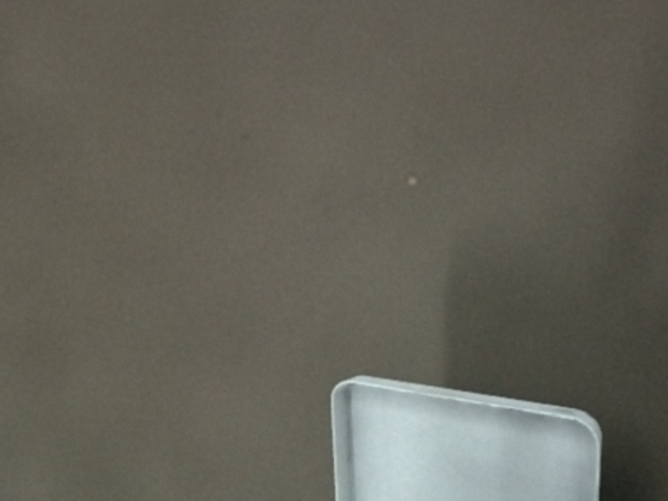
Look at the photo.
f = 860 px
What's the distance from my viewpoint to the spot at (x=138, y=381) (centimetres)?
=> Around 49.5 centimetres.
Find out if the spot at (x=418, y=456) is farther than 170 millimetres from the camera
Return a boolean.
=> True
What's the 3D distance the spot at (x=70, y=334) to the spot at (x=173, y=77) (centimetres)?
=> Estimated: 17.7 centimetres.
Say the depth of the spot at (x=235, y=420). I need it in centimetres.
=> That's 46.7 centimetres.
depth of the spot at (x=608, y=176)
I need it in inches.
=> Maybe 13.8 inches.
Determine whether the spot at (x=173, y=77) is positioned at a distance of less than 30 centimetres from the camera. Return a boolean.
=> False
